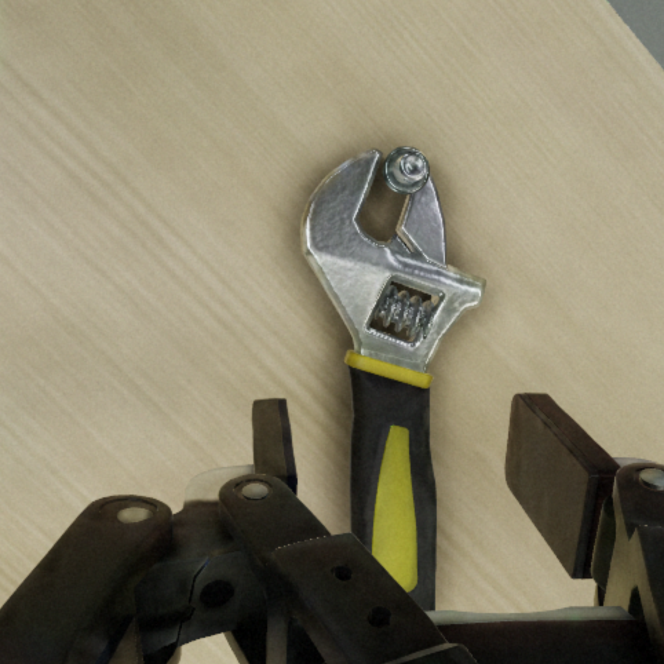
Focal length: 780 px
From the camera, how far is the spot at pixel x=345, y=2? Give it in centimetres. 23.6 centimetres
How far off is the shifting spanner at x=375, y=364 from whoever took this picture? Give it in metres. 0.235 metres
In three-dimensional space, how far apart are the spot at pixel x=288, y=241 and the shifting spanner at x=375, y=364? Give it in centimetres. 4.6 centimetres
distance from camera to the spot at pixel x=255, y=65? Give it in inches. 9.2 inches
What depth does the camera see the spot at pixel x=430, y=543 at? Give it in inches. 9.6 inches
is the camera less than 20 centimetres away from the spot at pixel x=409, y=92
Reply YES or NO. NO
